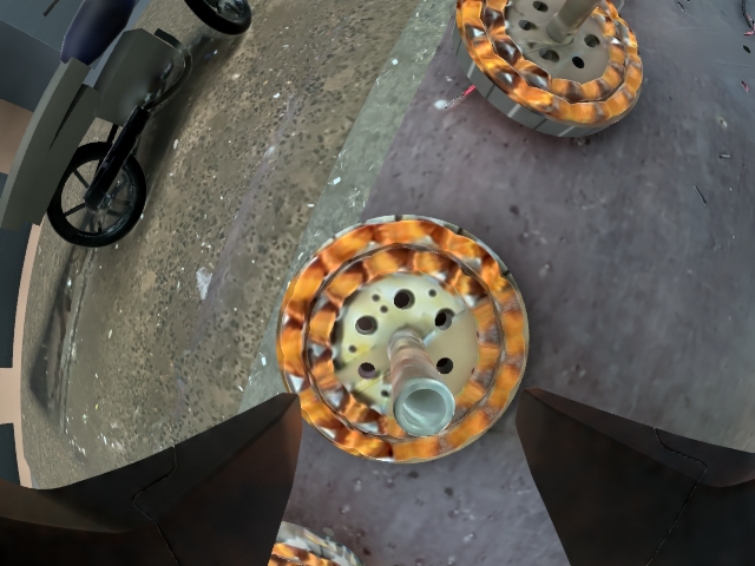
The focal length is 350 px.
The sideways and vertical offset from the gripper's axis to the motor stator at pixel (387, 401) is 0.1 inches to the left and 1.6 inches down.
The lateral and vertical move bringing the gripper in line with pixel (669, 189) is 6.7 inches to the right and 2.9 inches up.
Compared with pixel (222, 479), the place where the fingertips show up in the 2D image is higher.
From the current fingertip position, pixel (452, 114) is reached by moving 1.6 inches to the right, 4.5 inches up and 5.9 inches forward.
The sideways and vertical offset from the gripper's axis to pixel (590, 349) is 4.3 inches to the right and 0.9 inches down.
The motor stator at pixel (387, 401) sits 3.5 inches from the gripper's fingertips.
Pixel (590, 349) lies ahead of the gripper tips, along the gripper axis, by 3.4 inches.
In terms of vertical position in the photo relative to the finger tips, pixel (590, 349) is further up.
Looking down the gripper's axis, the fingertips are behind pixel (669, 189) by 3.7 inches.
